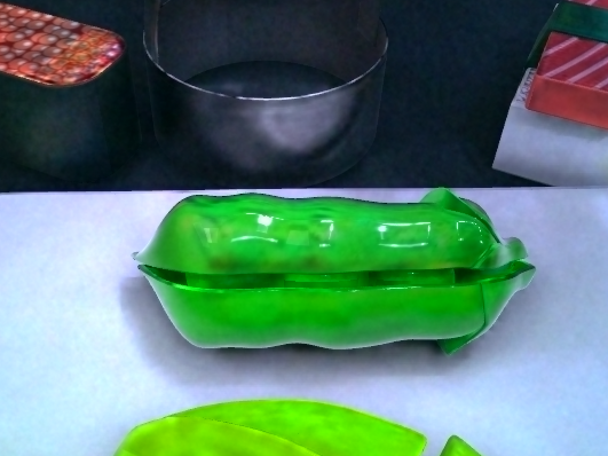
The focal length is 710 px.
Let me know how far beyond the green pea pod toy @ x=230, y=316 the metal container @ x=221, y=147 sits along the viewing direction. (in metres) Answer in JSON. Answer: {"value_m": 0.060}
What distance separates the striped toy food @ x=583, y=140 from the camera? (in metres) Answer in JSON. Answer: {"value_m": 0.203}
Answer this for the image: pixel x=287, y=56 closer to the camera than the toy sushi roll @ x=6, y=103? Answer in JSON. Answer: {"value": false}
Looking at this photo, is pixel x=50, y=407 or pixel x=6, y=60 farther from where the picture was taken? Answer in JSON. Answer: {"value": "pixel x=6, y=60"}
Work out how far the striped toy food @ x=583, y=140 is from pixel x=50, y=407. (in metres) Answer in JSON. Answer: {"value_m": 0.157}
